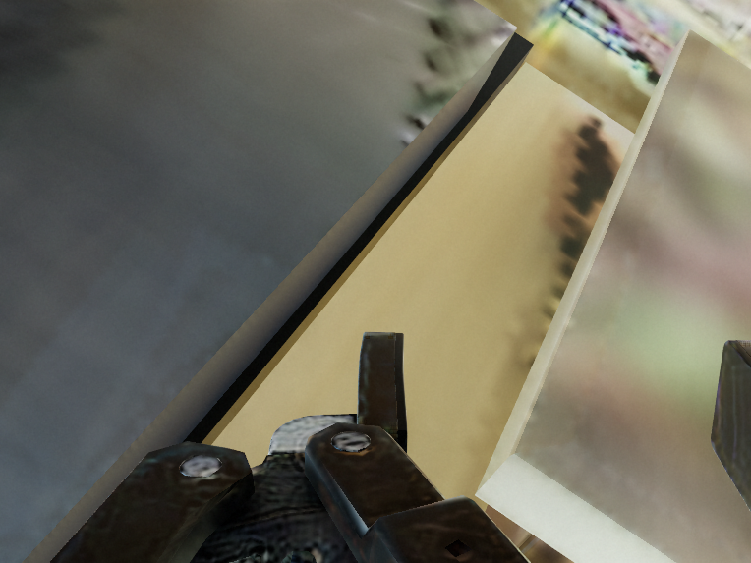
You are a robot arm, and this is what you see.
Looking at this frame, how far are the fingertips from the point at (169, 299)?
a) 4 inches
b) 6 inches
c) 3 inches
a
